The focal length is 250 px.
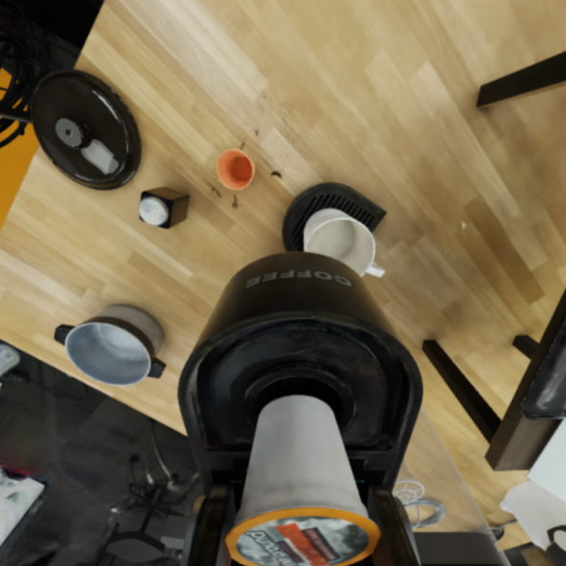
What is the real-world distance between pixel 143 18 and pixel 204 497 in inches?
17.01

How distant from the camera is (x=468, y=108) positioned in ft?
0.972

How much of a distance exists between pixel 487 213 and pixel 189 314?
0.471m

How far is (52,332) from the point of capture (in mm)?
448

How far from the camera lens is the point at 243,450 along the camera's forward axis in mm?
140

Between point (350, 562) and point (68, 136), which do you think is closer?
point (350, 562)

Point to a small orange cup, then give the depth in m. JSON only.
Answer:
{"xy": [231, 177], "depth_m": 0.322}

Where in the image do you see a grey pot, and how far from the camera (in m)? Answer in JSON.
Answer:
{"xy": [120, 357], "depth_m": 0.458}

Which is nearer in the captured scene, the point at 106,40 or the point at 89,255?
the point at 106,40

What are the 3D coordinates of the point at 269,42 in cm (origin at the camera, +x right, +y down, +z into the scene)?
(-1.4, -25.6, 27.7)

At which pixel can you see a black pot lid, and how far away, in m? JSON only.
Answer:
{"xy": [60, 114], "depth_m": 0.295}

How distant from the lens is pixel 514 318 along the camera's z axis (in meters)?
0.416

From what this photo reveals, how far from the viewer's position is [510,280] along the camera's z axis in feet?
1.270

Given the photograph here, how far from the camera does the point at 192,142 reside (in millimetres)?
319

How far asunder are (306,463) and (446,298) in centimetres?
41.4

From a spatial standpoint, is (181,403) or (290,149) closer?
(181,403)

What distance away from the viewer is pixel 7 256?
38.9cm

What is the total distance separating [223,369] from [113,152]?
1.067ft

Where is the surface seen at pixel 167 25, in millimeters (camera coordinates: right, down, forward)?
(-120, -268, 274)

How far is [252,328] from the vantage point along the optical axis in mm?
113
